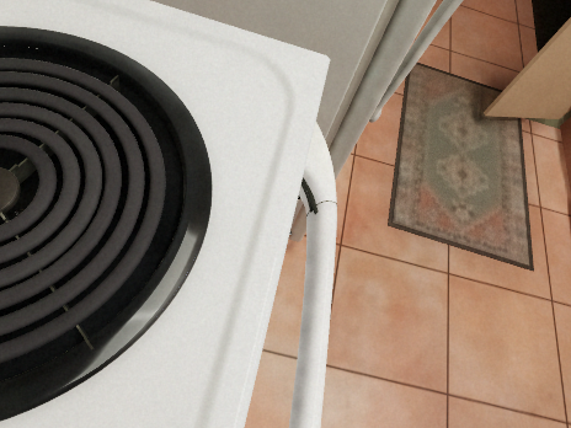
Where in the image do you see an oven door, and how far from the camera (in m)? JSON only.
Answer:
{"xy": [308, 370], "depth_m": 0.278}

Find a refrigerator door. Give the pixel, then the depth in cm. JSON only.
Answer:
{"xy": [387, 75], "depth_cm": 59.4}

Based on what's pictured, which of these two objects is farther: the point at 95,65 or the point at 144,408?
the point at 95,65

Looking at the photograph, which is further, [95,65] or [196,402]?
[95,65]

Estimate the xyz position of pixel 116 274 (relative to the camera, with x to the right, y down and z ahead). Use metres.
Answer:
(-0.087, 0.031, 0.212)

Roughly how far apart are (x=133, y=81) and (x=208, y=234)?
0.399ft

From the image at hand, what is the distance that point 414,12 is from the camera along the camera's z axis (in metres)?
0.503

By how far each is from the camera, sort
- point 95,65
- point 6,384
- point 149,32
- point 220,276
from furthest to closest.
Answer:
point 149,32 → point 95,65 → point 220,276 → point 6,384

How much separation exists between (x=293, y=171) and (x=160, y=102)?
0.324 ft

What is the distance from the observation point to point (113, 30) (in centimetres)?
29.8

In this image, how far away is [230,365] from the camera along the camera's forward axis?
0.677 feet

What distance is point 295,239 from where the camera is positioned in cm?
114.1

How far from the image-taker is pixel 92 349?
0.650ft

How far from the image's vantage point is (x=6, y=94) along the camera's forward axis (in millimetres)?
249

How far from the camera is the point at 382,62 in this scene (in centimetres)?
57.6

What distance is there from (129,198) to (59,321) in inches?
2.83

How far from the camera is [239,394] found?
0.201m

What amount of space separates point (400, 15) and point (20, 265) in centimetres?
49.5

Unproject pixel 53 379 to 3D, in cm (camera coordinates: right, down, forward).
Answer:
(-10.6, 7.6, 19.0)
